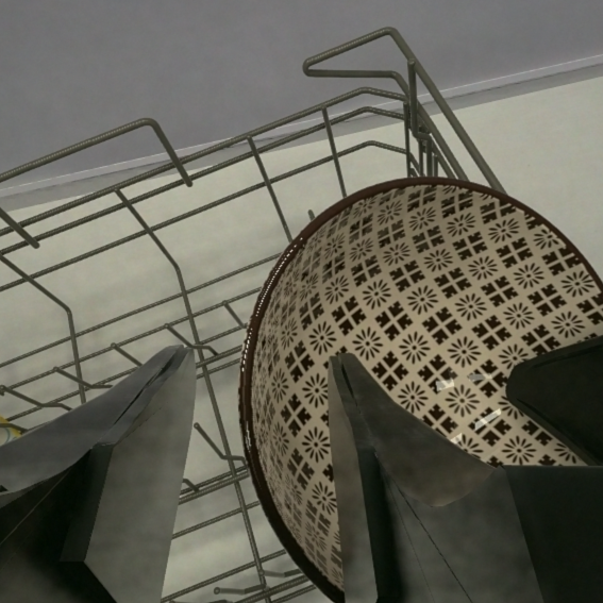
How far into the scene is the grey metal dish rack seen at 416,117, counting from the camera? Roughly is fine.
15 inches or so.
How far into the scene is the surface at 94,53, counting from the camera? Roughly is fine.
22 inches or so.
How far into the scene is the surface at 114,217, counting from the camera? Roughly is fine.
26 inches or so.
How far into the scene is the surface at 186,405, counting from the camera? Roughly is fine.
5 inches or so.
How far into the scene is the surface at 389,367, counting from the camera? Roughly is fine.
8 inches or so.
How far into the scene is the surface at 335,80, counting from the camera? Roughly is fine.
24 inches or so.
